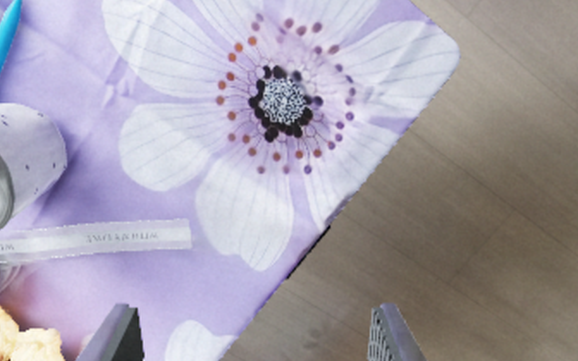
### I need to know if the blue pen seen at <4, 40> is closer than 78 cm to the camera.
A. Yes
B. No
A

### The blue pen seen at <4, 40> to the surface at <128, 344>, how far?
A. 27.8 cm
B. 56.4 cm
A

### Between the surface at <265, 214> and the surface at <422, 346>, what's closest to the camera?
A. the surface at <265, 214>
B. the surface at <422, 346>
A

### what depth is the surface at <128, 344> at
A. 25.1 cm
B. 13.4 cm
B

